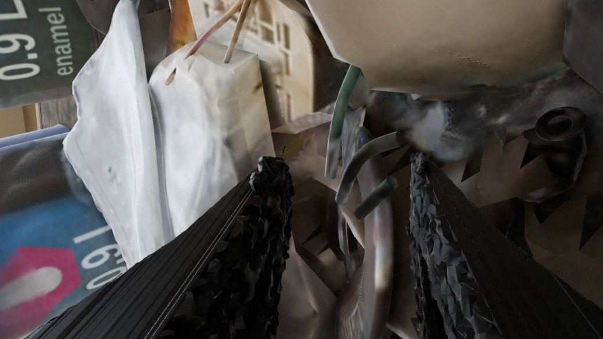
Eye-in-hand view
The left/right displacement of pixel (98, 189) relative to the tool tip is 14 centimeters to the left.
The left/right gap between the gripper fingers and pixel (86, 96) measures 15 centimeters to the left.
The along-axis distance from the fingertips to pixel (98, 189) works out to 10 centimeters.
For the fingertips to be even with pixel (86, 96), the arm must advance 13 centimeters.
